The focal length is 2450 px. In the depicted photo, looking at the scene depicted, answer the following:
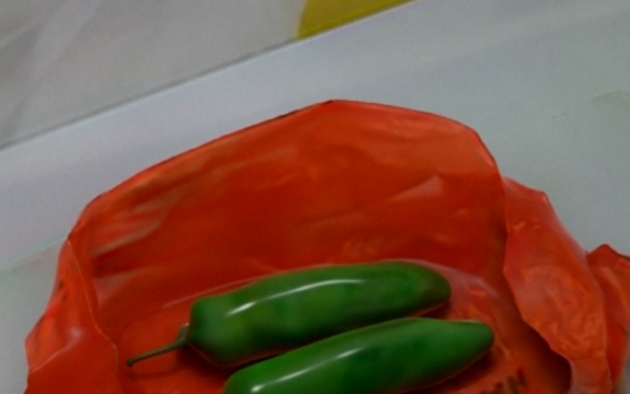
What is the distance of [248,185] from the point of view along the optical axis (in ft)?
3.871

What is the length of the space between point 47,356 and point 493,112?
0.303 m

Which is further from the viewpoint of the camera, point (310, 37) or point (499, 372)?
point (310, 37)

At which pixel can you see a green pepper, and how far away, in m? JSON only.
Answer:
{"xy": [330, 377], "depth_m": 1.117}

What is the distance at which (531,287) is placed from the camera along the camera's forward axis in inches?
44.68

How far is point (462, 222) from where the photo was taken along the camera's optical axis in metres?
1.190

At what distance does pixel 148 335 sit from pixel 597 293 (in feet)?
0.711

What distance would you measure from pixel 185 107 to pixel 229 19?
0.053m

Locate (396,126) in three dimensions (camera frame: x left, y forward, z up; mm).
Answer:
(-39, 1180, 34)

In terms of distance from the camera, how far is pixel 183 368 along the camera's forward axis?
1.167 meters

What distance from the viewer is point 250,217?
3.900ft

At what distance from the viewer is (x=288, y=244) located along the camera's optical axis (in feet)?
3.941

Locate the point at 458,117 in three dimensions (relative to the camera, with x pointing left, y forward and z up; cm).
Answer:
(-7.5, 128.3, 4.2)

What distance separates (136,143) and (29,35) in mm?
81

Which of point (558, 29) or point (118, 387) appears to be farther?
point (558, 29)

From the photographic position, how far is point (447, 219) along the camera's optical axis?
119.1 centimetres

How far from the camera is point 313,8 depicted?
4.355ft
